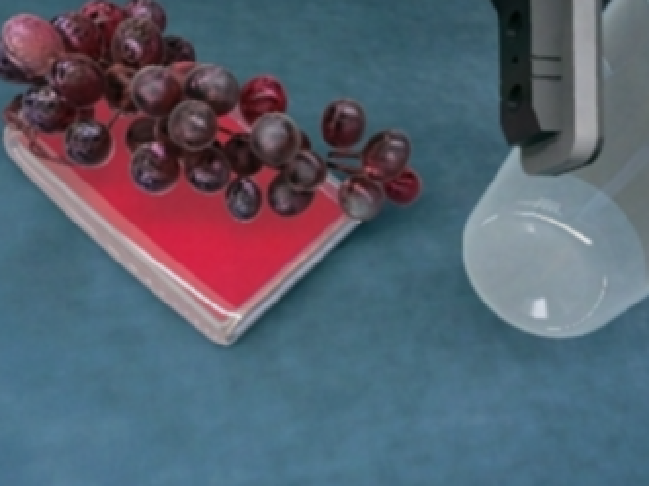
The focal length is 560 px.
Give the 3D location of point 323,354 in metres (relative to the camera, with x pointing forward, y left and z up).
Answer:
(0.216, 0.000, -0.044)

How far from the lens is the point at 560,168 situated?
12.3cm

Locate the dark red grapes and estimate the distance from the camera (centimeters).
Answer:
[149,84], 18.7 centimeters

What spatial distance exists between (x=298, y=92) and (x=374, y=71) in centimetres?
4.5

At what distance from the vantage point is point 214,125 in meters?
0.18

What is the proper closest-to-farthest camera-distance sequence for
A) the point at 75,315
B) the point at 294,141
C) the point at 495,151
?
the point at 294,141, the point at 75,315, the point at 495,151

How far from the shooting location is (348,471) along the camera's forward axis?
19.4cm

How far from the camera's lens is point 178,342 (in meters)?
0.21

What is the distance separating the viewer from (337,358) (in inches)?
8.49

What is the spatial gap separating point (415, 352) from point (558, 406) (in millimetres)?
61

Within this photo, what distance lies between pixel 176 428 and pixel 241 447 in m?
0.02

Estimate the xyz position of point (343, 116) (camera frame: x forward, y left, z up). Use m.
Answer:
(0.203, -0.007, 0.045)

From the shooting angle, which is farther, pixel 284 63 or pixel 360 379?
pixel 284 63

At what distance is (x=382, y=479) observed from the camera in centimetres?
19.4

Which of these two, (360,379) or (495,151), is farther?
(495,151)

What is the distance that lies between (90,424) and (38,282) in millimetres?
60

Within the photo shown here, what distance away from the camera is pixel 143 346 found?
208 millimetres

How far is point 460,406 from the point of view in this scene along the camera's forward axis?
21.2cm
